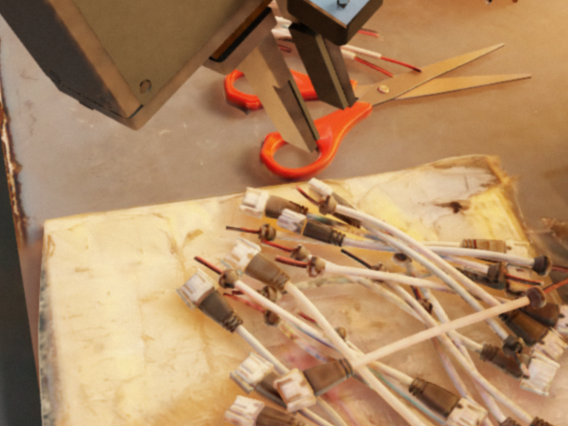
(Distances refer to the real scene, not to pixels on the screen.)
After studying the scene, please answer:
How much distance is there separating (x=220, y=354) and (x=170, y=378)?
0.083 feet

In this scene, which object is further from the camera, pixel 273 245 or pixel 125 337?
pixel 273 245

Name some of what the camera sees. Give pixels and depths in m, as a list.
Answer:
- red handled scissors (405, 90): 0.527 m
- white wire (255, 417): 0.376 m

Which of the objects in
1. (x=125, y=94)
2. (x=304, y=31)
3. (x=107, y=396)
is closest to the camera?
(x=125, y=94)

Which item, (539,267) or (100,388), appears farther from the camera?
(539,267)

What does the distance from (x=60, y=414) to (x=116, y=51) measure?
0.612ft

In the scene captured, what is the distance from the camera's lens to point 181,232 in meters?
0.45

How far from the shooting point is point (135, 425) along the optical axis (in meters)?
0.38

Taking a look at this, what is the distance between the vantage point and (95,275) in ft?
1.40

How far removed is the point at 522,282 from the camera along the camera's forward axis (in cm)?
42.9

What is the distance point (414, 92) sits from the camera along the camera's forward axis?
0.53 meters

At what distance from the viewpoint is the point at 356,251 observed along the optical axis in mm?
452

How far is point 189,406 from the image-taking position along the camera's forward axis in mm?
391

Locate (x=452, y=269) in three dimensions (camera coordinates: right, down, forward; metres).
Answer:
(0.078, 0.026, 0.429)

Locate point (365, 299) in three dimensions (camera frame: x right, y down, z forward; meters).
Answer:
(0.038, 0.041, 0.435)

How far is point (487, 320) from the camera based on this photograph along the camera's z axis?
1.355ft

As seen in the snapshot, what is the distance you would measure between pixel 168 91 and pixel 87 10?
4.1 cm

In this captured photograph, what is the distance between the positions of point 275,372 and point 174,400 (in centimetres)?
4.6
